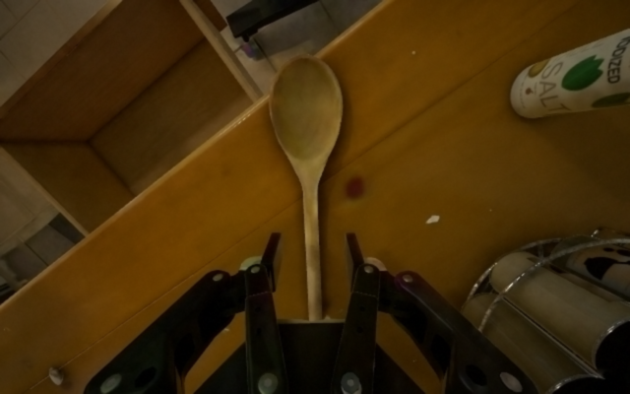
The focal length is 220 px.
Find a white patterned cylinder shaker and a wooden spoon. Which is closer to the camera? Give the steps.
White patterned cylinder shaker: at (578, 90), depth ≈ 13.2 cm
Wooden spoon: at (307, 78), depth ≈ 16.4 cm
Comparison: 13.2 < 16.4
Closer: white patterned cylinder shaker
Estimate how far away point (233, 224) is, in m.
0.199
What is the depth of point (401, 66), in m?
0.171
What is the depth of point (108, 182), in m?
0.417
